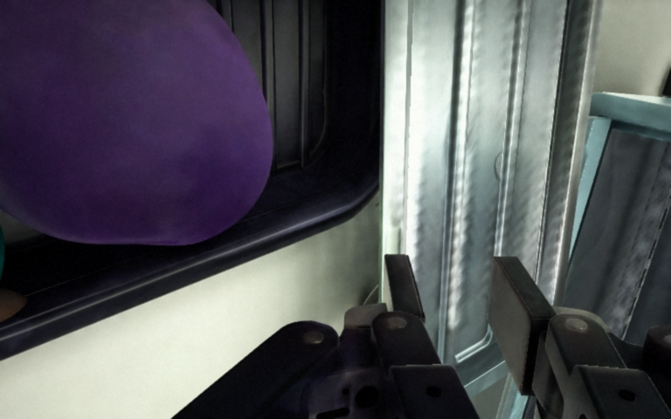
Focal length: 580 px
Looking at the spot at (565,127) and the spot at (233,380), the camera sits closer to the spot at (233,380).
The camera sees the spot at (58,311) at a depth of 162 mm.
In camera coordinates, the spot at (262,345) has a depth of 116 mm.
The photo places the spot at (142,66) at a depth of 118 mm.
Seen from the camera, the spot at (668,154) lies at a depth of 381 mm.
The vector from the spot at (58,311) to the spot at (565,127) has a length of 233 mm.
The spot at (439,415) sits 90 mm from the camera.
